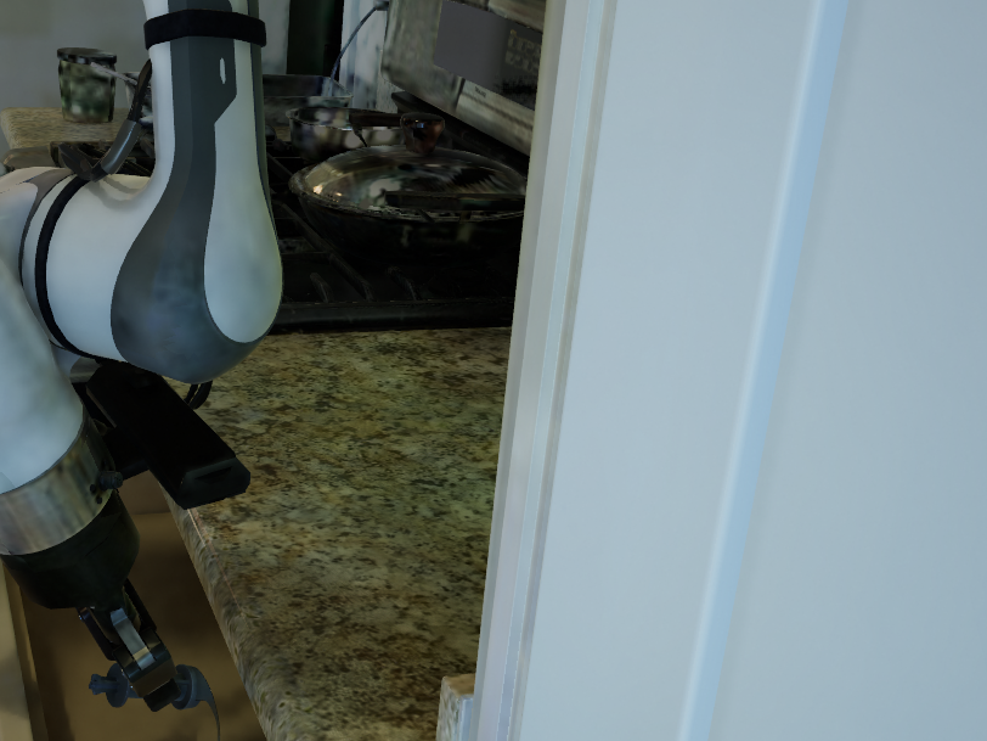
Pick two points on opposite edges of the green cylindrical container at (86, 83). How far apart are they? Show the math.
Real size: about 11.5 cm
Edges: (86, 48), (86, 123)
Size in the image = 123 - 48 = 75 px
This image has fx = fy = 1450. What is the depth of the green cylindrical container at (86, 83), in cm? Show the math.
Depth = focal length * real size / size in the image = 1450 * 11.5 / 75 = 222.3 cm
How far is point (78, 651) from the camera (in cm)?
108.7
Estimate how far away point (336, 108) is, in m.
2.00
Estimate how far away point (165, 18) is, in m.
0.69
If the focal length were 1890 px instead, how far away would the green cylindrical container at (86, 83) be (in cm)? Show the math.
Depth = focal length * real size / size in the image = 1890 * 11.5 / 75 = 289.8 cm
